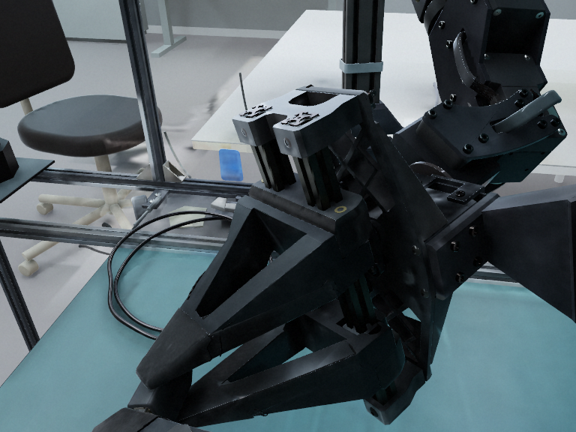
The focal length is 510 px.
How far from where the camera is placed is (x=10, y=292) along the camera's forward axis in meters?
1.06

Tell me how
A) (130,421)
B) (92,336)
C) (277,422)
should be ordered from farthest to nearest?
(92,336) → (277,422) → (130,421)

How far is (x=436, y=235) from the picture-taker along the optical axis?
0.664 feet

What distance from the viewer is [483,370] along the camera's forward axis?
51.7 centimetres

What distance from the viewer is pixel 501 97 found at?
0.27m

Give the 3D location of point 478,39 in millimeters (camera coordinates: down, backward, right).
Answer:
(-95, -271, 103)

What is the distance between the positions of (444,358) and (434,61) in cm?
33.6

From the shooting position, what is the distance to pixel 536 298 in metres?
0.60

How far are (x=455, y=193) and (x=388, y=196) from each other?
0.107 ft

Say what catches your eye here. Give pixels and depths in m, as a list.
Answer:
- coiled black cable (223, 217): 0.725 m

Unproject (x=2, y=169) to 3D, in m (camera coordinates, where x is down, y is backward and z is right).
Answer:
(-0.074, -0.840, -0.447)

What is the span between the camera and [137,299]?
2.071ft

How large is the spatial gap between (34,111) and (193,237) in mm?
1463

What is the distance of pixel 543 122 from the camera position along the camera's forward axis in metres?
0.25

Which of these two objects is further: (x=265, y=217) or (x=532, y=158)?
(x=532, y=158)

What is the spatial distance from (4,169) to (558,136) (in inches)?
32.65

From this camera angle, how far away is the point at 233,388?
0.20 metres

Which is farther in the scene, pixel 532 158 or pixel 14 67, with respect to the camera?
pixel 14 67
